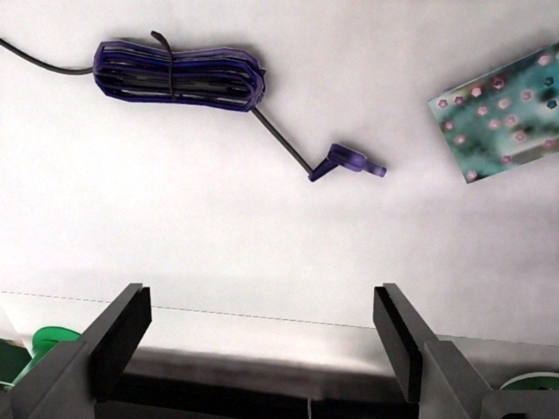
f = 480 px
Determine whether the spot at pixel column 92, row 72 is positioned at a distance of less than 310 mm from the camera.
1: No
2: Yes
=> 2
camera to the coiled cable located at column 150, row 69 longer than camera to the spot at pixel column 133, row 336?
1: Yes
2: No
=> 1
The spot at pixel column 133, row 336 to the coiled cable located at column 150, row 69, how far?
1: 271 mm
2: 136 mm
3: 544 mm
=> 2
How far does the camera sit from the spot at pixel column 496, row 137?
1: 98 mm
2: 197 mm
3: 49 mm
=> 2
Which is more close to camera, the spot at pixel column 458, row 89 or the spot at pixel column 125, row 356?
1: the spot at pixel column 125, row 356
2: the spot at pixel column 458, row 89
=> 1
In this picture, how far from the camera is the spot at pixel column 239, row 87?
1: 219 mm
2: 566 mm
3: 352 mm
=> 1
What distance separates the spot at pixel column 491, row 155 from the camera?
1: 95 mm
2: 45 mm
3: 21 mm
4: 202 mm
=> 4
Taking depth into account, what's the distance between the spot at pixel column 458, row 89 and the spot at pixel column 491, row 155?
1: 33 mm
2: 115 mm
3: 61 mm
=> 1
